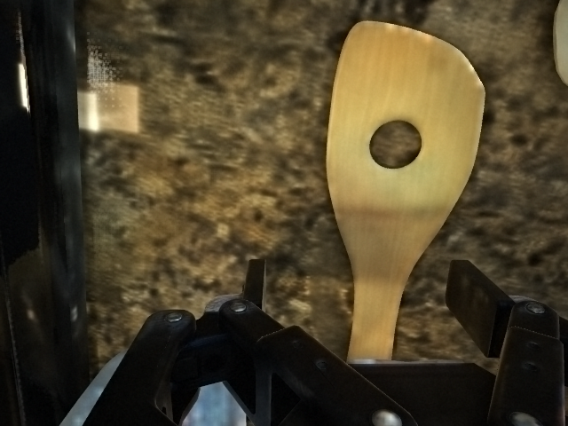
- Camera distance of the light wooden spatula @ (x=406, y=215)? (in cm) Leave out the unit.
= 16.2
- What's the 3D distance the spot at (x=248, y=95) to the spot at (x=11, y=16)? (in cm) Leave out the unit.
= 8.1
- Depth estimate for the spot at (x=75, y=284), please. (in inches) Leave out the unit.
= 6.7
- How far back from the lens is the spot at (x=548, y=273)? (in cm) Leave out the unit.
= 18.0
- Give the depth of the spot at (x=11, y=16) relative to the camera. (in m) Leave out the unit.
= 0.124
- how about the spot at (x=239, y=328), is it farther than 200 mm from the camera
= no
